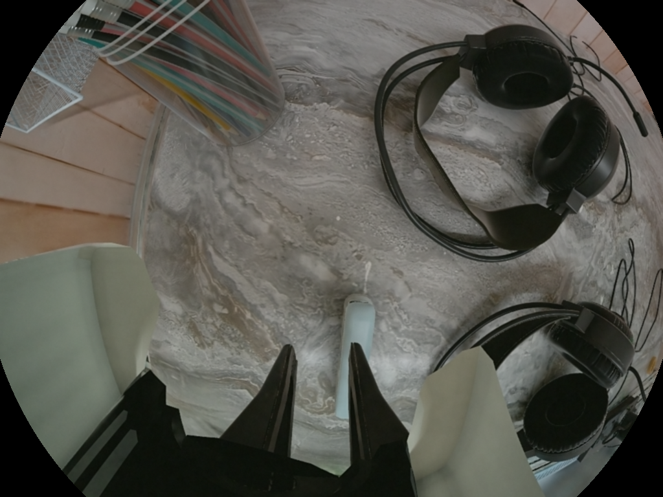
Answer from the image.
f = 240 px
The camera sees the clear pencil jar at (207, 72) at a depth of 95 millimetres.
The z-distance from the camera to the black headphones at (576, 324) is 113 millimetres.
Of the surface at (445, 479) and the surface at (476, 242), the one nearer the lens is the surface at (445, 479).
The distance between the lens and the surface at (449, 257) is 181 millimetres.
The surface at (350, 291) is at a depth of 186 millimetres.
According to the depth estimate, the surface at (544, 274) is 173 millimetres from the camera.
